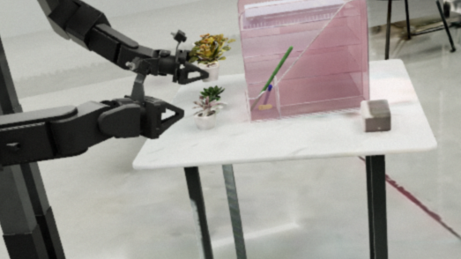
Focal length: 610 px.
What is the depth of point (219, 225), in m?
2.667
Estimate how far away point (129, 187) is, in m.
3.160
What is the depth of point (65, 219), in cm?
293.2
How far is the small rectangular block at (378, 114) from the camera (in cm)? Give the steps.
Real span: about 6.7 cm
Edges: (361, 116), (391, 114)
Span in pixels = sqrt((391 - 361)^2 + (116 - 114)^2) = 30 px
Depth = focal length * real span / span in pixels = 610 * 6.7 / 30 = 136.2 cm
